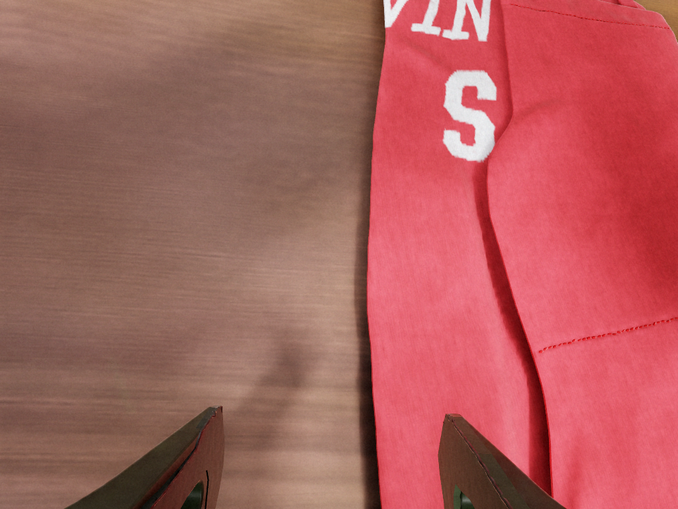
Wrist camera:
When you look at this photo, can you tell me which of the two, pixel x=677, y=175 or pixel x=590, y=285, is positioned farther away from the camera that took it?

Pixel x=677, y=175 is farther.

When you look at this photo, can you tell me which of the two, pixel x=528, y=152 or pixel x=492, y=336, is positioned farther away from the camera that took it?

Pixel x=528, y=152 is farther.

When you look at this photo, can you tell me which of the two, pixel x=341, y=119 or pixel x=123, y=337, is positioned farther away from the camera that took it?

Pixel x=341, y=119 is farther.

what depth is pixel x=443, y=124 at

I'd say 18.3 cm.

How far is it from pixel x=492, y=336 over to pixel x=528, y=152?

Around 8.6 cm, point to point.

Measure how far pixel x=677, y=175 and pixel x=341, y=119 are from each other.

Just about 15.8 cm.

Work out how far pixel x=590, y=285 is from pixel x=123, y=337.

Best guess: 17.2 cm.

